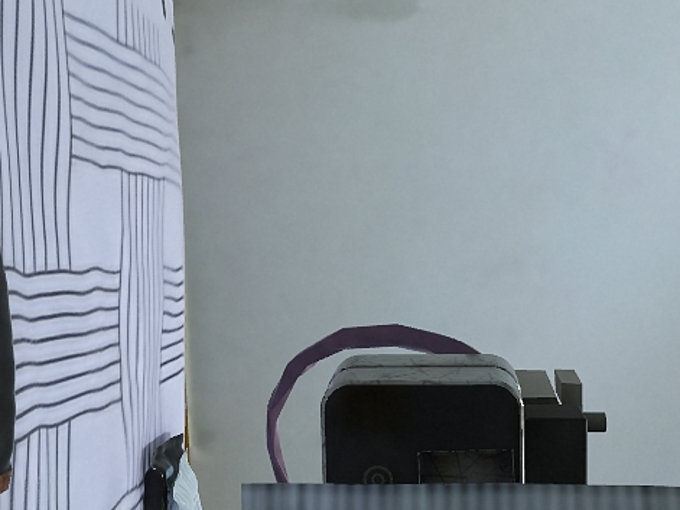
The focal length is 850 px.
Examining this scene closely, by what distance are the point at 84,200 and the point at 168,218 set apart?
134mm

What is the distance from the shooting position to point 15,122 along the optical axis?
37.4 centimetres

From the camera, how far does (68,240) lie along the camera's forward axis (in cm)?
41.6

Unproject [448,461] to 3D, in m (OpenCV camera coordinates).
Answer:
(0.023, 0.045, 0.183)

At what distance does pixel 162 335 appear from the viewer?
0.551 m

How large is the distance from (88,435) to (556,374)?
0.291m

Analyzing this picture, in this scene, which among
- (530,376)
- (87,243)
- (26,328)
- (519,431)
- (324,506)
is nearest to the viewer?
(324,506)

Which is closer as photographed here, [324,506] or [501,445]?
[324,506]

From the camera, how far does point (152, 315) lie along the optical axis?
1.718 ft

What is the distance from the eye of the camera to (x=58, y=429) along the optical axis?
40.6 centimetres

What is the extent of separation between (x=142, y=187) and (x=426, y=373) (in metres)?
0.364

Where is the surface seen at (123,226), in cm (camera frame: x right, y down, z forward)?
(-11.9, -1.6, 47.7)

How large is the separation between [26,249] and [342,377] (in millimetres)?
245

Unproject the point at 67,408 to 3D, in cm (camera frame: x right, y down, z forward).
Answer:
(-13.0, 7.3, 41.3)

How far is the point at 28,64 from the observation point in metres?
0.384

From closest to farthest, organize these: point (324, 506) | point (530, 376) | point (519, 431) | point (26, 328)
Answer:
point (324, 506) → point (519, 431) → point (530, 376) → point (26, 328)

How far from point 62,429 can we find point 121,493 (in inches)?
2.85

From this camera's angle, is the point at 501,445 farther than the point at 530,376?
No

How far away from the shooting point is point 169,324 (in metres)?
0.568

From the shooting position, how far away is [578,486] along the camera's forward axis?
0.253 feet

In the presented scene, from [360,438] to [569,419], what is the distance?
0.043 meters

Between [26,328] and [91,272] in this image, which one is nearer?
[26,328]

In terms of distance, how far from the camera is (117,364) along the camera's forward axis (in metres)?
0.472
